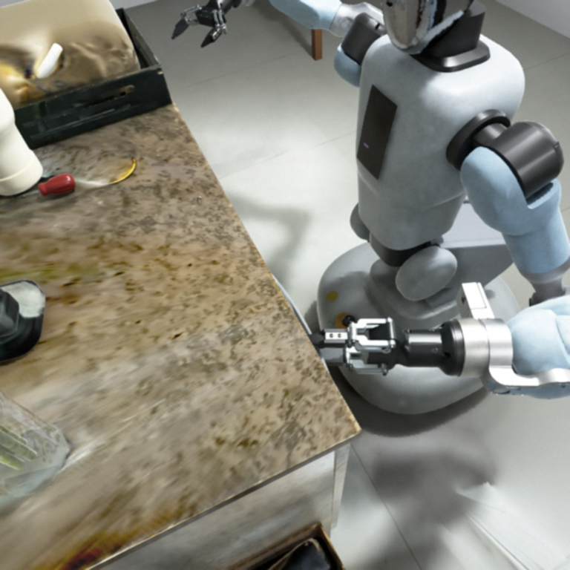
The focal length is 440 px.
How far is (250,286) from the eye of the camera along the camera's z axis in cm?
56.2

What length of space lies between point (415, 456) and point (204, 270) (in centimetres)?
101.1

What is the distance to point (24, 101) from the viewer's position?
74.7 cm

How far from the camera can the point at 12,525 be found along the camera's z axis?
1.355ft

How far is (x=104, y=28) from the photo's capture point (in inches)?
28.89

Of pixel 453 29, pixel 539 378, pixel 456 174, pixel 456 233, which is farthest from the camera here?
pixel 456 233

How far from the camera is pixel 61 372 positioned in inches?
20.02

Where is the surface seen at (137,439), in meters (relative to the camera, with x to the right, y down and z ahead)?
(-0.151, 0.158, 0.453)

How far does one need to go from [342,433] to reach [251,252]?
0.270 m

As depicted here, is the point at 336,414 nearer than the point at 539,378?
Yes

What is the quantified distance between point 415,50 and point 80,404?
2.152 feet

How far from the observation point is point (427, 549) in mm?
1157

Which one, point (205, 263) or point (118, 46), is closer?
point (205, 263)

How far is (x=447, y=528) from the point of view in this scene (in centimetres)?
118.2

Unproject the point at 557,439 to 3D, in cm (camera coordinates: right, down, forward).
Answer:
(80.1, 45.4, 129.4)

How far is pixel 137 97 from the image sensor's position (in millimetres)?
797

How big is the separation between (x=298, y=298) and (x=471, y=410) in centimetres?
69.5
